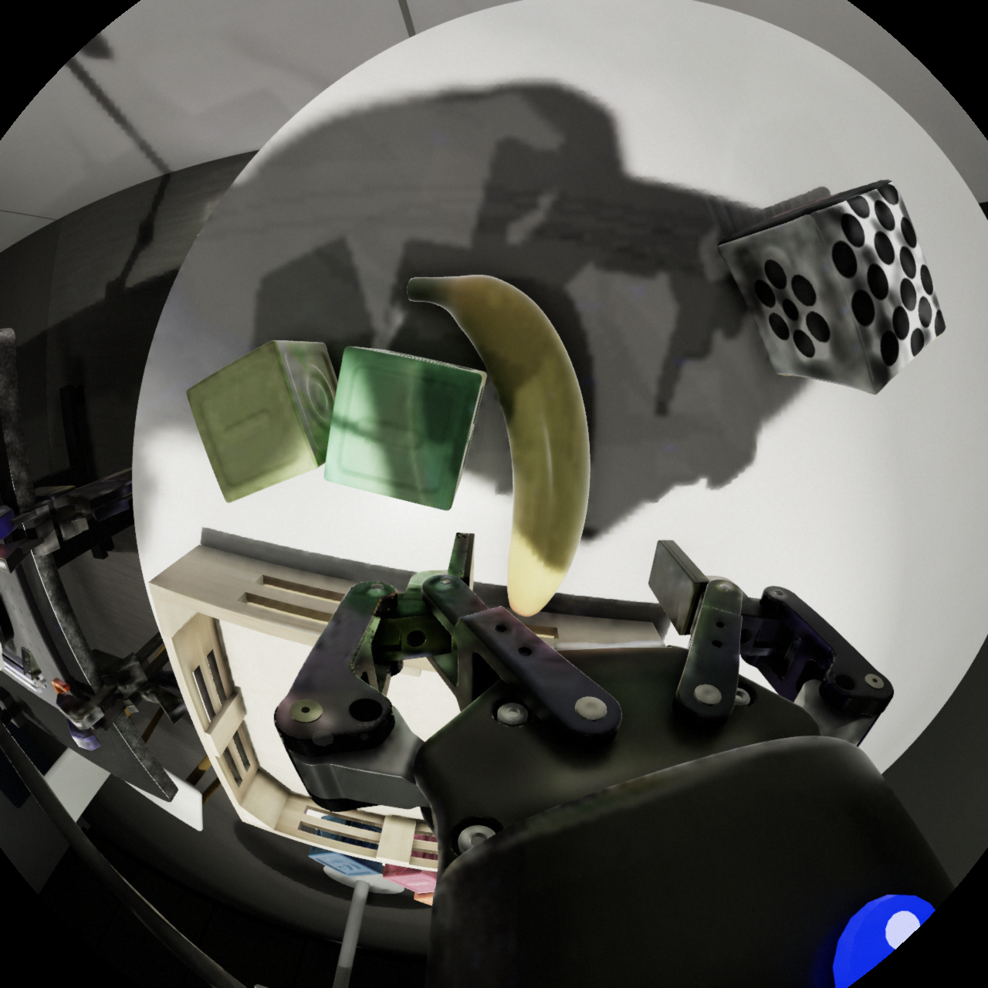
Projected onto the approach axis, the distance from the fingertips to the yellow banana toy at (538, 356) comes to 17 millimetres.
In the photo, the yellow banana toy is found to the left of the gripper.
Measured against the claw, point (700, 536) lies right.
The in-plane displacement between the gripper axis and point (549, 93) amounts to 1 millimetre to the right and 229 millimetres up.
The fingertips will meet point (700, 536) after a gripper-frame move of 90 millimetres to the right, 17 millimetres down and 50 millimetres forward.
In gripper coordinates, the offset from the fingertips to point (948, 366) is 330 millimetres to the right, 115 millimetres up and 49 millimetres forward.
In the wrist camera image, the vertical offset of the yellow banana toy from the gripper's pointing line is 76 millimetres up.
